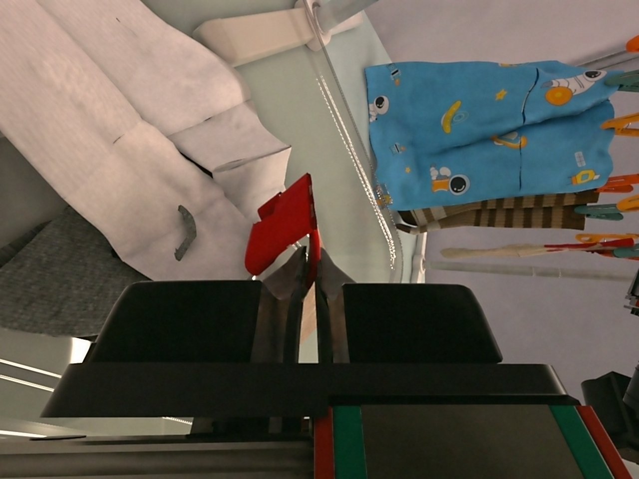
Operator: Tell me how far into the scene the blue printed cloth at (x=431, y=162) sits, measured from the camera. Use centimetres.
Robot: 43.6 centimetres
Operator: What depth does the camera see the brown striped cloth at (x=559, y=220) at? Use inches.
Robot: 15.4 inches
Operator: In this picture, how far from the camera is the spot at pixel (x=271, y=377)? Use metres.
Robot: 0.026 metres
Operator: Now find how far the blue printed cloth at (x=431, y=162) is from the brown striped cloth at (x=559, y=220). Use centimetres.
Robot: 22.8 centimetres
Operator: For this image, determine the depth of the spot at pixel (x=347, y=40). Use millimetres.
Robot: 393 millimetres
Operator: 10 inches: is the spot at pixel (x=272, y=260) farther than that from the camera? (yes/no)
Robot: No
